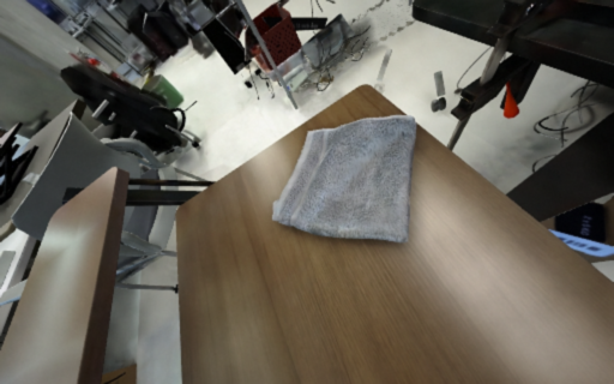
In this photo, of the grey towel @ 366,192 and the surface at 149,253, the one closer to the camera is the grey towel @ 366,192.
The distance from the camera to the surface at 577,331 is fifteen centimetres.
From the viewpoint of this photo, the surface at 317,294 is twenty-three centimetres away.
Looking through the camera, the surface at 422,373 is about seventeen centimetres away.
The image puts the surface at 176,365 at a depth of one hundred centimetres.
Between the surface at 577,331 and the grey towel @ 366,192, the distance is twenty centimetres.
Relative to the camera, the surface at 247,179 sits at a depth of thirty-five centimetres.
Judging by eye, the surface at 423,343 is eighteen centimetres from the camera.
